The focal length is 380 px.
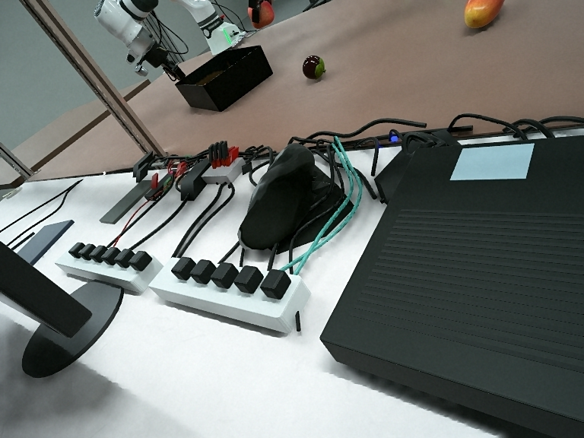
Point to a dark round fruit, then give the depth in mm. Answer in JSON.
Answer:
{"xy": [312, 71], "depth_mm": 985}

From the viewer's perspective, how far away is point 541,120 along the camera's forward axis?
1.583 feet

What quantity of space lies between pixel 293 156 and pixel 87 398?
476 millimetres

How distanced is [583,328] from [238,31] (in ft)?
6.878

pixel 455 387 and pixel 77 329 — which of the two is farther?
pixel 77 329

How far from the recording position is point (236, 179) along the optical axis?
80.5cm

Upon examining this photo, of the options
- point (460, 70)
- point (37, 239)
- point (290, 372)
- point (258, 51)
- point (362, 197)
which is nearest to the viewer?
point (290, 372)

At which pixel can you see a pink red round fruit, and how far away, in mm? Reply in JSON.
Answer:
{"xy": [268, 14], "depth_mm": 1167}

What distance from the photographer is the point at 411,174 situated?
47.6 centimetres

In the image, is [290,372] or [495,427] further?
[290,372]

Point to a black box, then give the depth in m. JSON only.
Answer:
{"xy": [241, 71], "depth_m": 1.189}

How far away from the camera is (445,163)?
0.462m

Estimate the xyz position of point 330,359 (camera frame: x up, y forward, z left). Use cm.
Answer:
(-14.5, 38.9, -4.0)

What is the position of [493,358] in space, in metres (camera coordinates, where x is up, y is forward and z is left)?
(-0.103, 0.277, -0.149)

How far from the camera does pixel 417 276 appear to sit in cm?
35.9

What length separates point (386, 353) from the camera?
1.040ft

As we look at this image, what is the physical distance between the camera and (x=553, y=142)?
1.336 feet

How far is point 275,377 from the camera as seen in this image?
40.3 centimetres

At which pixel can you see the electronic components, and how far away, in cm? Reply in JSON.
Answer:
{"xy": [192, 183], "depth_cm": 82.8}

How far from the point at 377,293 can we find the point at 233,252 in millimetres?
303

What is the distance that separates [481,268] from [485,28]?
0.671 meters
